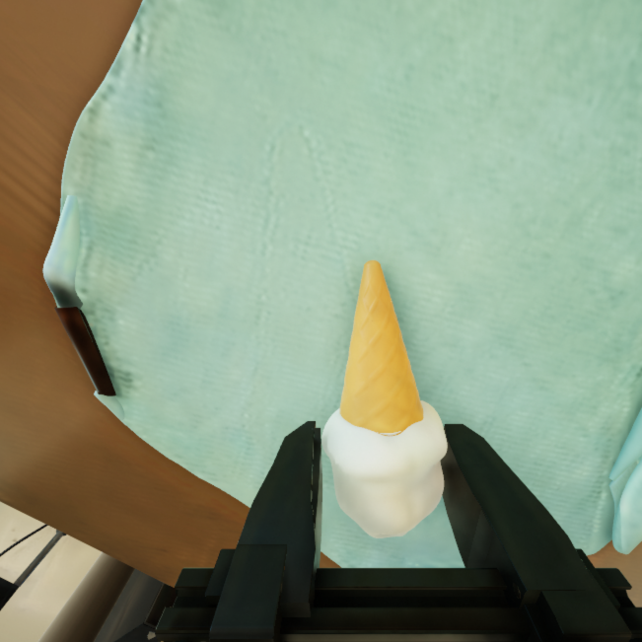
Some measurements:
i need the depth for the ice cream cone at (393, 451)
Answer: about 8cm
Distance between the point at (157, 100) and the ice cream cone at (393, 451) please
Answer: about 12cm
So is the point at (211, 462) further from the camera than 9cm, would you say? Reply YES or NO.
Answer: YES
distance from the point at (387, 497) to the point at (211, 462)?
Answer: about 10cm
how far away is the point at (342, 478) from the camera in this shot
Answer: about 9cm
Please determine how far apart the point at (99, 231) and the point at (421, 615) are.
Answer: about 14cm
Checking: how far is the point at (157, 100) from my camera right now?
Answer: about 8cm
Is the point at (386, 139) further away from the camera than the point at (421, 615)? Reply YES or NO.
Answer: YES
